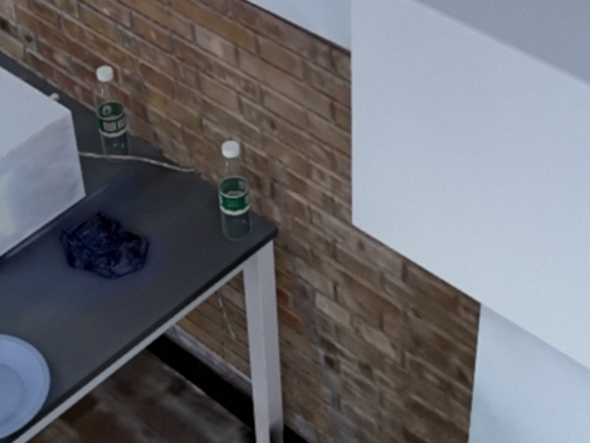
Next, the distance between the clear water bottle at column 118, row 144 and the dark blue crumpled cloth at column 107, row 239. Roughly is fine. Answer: They're about 0.3 m apart.
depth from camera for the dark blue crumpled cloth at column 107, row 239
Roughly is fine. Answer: I'd estimate 3.0 m.
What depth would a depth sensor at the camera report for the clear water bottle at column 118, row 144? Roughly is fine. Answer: About 3.1 m.
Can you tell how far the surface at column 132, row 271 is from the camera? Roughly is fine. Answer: It's roughly 2.9 m from the lens.
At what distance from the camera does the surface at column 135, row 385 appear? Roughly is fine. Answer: I'd say 3.7 m.
